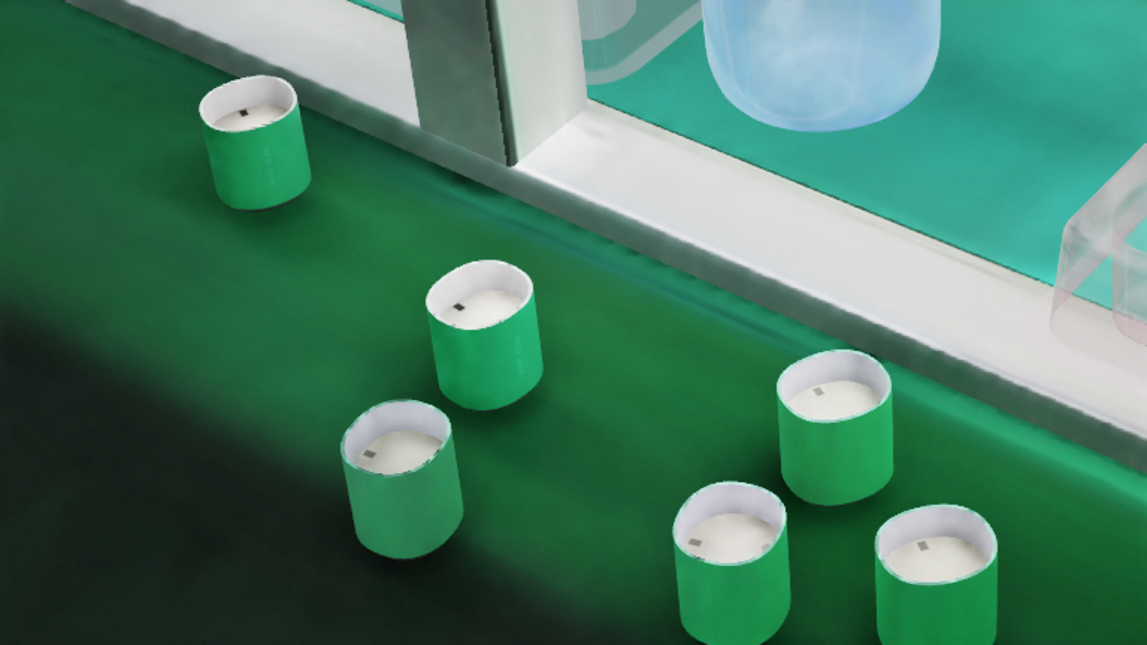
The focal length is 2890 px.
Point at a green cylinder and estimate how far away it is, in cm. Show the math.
Location: (932, 544)
Endpoints: (875, 574), (997, 574)
Span in the image = 997 - 875 = 122 px
True span: about 3.1 cm
Depth = focal length * true span / span in the image = 2890 * 3.1 / 122 = 73.4 cm
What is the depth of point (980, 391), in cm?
82.8
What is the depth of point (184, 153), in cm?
95.6
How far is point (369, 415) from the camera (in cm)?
79.6
